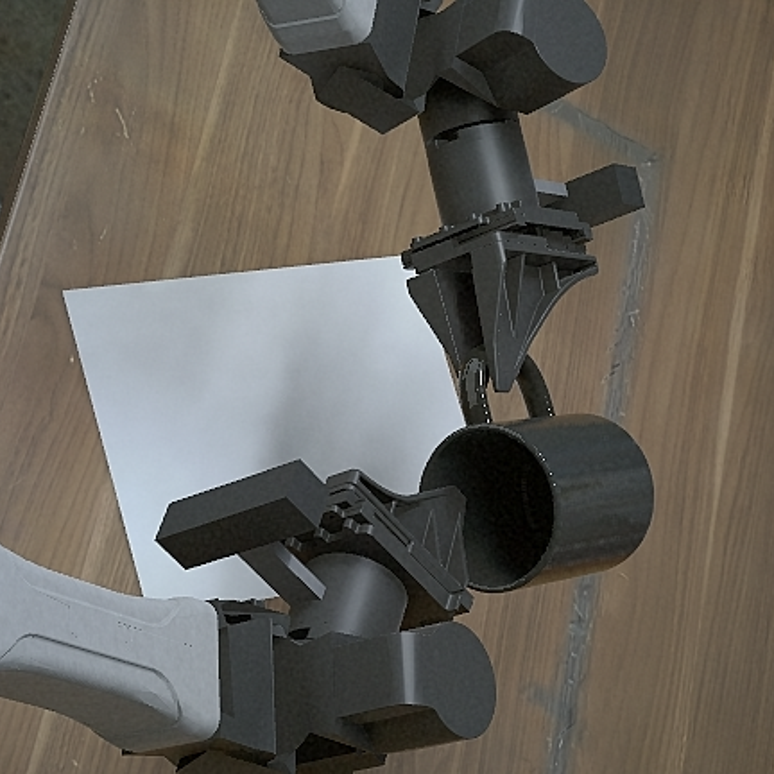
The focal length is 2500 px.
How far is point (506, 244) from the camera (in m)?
1.368
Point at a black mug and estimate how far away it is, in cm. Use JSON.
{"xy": [558, 493], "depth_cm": 131.4}
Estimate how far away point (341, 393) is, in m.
1.661
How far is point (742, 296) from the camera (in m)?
1.892
